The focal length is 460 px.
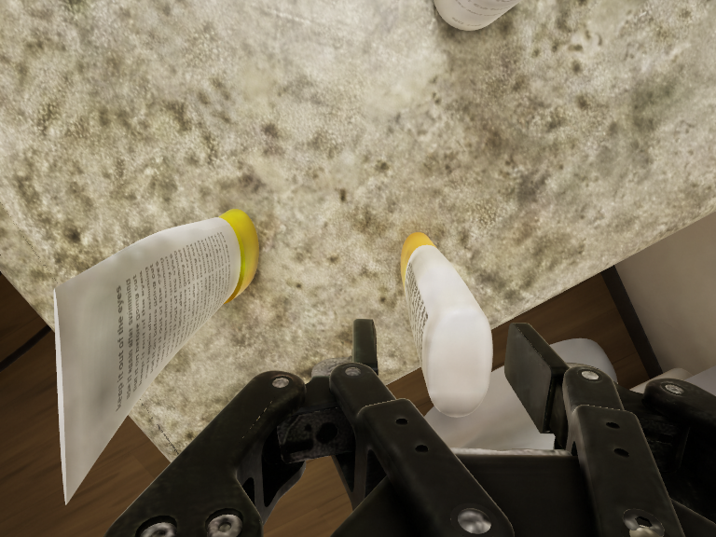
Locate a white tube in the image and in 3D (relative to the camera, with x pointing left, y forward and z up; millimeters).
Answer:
[160,299], at (64, 149, -10)

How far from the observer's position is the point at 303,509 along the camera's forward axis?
138.2 centimetres

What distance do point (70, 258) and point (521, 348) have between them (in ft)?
0.81

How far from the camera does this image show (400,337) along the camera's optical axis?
27.6cm

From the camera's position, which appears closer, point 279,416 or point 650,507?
point 650,507

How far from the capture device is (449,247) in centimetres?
25.9

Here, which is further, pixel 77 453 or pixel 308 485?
pixel 308 485

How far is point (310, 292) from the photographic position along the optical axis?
0.875ft

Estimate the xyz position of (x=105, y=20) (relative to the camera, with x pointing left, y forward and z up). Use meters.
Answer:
(0.123, 0.224, 0.122)

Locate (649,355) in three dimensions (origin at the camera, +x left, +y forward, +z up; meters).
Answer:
(-0.727, 1.141, -0.218)

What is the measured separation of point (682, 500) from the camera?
111mm

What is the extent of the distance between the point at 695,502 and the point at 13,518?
1.85m

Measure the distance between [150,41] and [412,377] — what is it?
44.36 inches

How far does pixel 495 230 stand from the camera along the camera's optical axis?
0.839 feet

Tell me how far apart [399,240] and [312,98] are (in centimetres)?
8.9

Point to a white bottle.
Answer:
[460,380]

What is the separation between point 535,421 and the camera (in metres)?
0.14

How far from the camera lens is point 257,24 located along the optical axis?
0.22 meters

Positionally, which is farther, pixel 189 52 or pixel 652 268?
pixel 652 268
